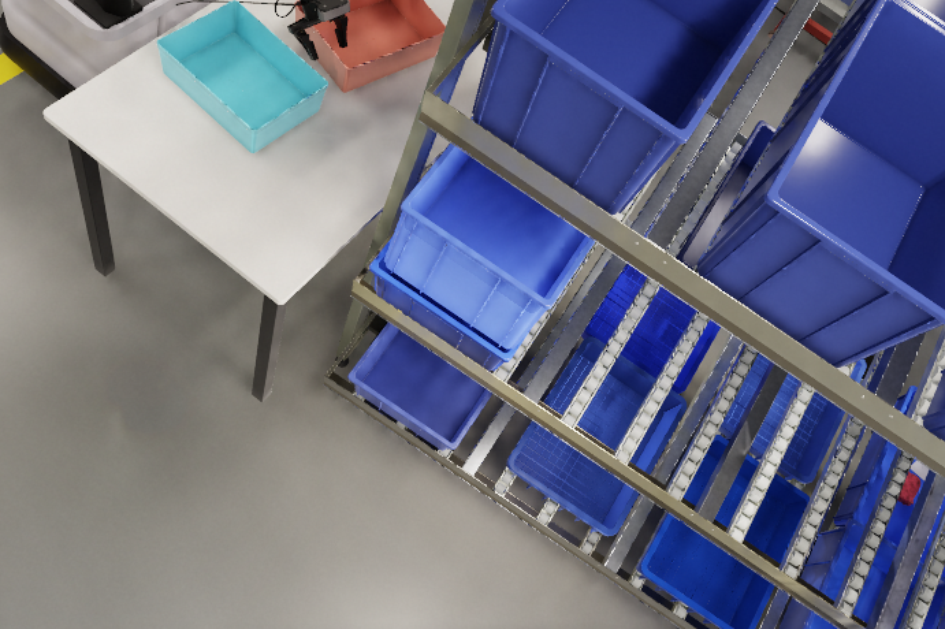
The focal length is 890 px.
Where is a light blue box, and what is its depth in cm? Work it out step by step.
Pixel: (265, 77)
Edge pixels: (188, 24), (296, 124)
Size in the image = sqrt((296 - 188)^2 + (124 - 24)^2) = 147 px
True size: about 33.6 cm
Distance from the camera = focal length * true size / size in the image = 890 * 33.6 / 147 = 203.4 cm
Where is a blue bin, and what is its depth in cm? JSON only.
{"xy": [870, 239], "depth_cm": 162.9}
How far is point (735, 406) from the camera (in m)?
2.665
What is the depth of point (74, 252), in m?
2.579
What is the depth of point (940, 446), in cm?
151.3
